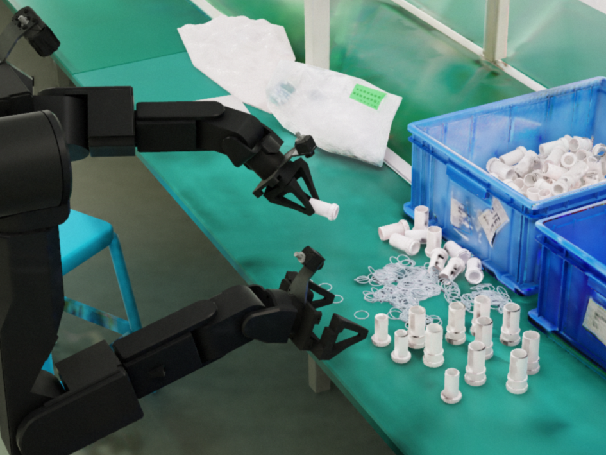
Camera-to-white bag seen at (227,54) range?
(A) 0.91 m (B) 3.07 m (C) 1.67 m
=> B
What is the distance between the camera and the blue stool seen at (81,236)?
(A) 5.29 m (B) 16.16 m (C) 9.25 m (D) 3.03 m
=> D
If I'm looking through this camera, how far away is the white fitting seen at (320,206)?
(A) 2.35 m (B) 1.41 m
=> A
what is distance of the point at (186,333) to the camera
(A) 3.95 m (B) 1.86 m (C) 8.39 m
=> B
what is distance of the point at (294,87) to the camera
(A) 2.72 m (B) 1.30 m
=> A
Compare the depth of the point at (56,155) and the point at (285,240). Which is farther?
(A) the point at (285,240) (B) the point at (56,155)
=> A
